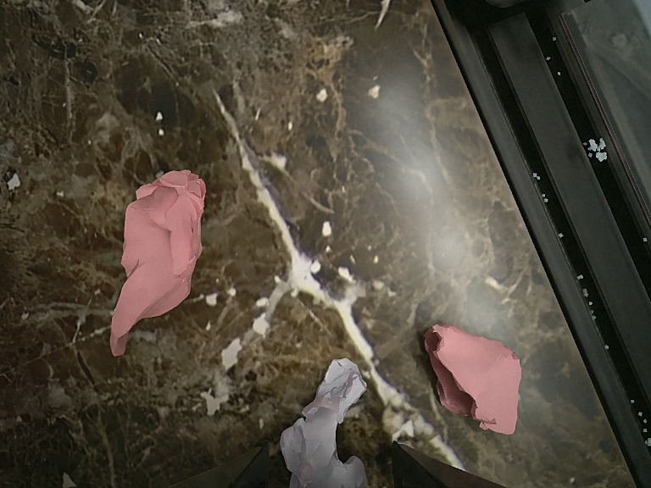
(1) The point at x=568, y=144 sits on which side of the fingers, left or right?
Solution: right
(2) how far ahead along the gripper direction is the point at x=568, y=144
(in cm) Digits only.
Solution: 1.0
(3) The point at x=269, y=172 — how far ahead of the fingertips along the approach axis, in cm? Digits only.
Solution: 1.2
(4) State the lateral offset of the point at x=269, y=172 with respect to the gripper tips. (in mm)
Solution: 32 to the left
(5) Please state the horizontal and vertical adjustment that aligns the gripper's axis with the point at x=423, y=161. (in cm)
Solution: 4.4 to the right, 14.0 up
